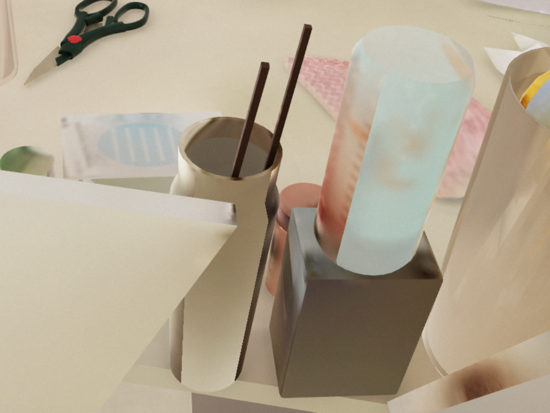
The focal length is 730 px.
the dark green handled scissors located at x=88, y=27 z-depth	0.809 m
farther from lens, the thin stick located at x=259, y=82 or the dark grey box located at x=320, y=310	the dark grey box
camera depth of pixel x=109, y=362	0.360 m
depth at pixel x=206, y=117	0.575 m
farther one between pixel x=119, y=130 and pixel x=483, y=392	pixel x=119, y=130
pixel x=188, y=275 z-depth	0.321 m
pixel x=457, y=88 camera range	0.336 m
viewer distance to pixel x=80, y=245	0.307 m
